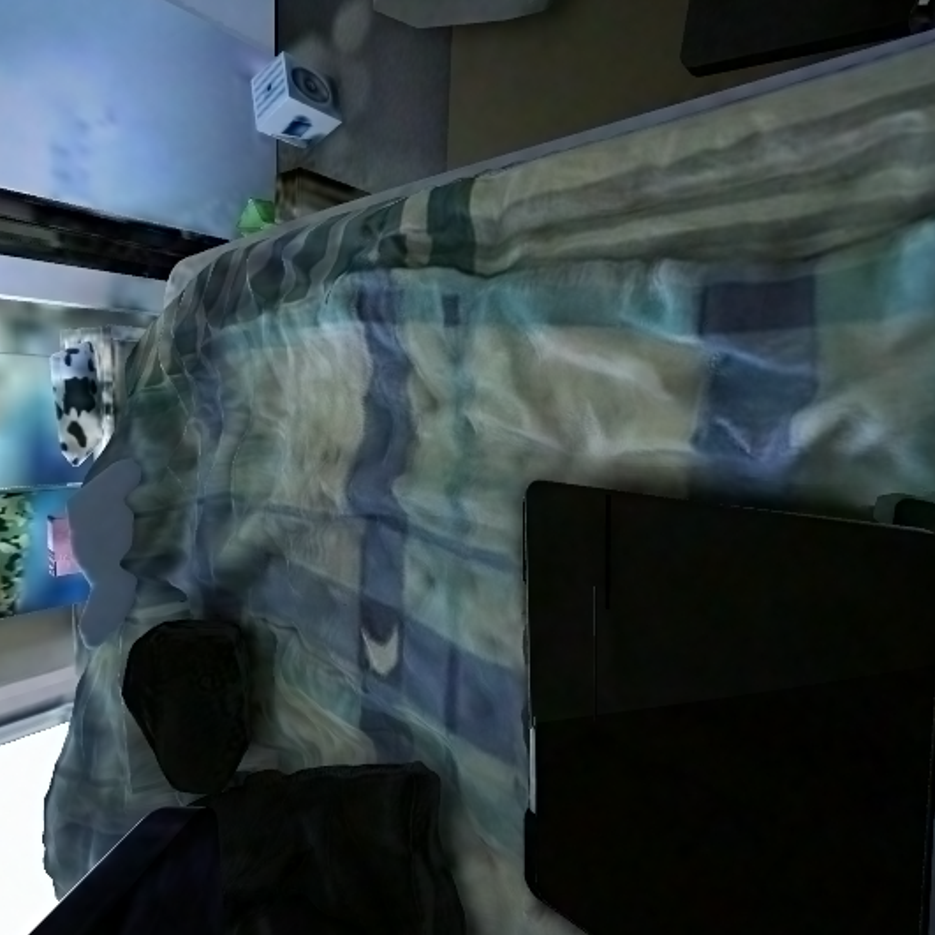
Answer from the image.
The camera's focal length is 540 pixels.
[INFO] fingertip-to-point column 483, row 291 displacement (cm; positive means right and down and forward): [-4.4, -14.3, +29.3]
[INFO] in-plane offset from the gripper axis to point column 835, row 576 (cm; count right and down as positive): [+12.7, +1.3]
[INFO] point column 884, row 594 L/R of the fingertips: right
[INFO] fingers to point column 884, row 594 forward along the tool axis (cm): 15.2
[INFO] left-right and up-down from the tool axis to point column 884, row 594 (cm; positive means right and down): [+14.3, +1.8]
